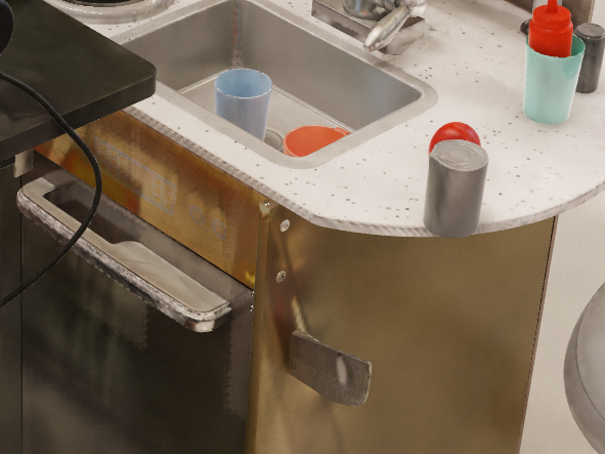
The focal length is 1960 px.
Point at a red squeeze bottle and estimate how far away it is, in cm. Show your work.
Location: (545, 34)
Edges: (529, 22), (573, 25)
Apparent span = sqrt((573 - 529)^2 + (25 - 22)^2) = 44 px
Actual span: about 3.5 cm
Depth = focal length * actual span / apparent span = 1960 * 3.5 / 44 = 155.9 cm
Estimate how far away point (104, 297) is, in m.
1.698
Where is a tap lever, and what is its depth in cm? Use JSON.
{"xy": [400, 5], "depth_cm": 167.4}
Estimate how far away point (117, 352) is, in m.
1.712
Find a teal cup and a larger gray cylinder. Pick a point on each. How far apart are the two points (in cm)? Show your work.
Teal cup: pixel (543, 78), depth: about 158.3 cm
Larger gray cylinder: pixel (460, 190), depth: about 143.2 cm
Offset across the image: about 10.8 cm
Depth offset = 158.3 - 143.2 = 15.1 cm
Distance = sqrt(offset across the image^2 + depth offset^2) = sqrt(10.8^2 + 15.1^2) = 18.6 cm
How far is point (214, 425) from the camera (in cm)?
164.5
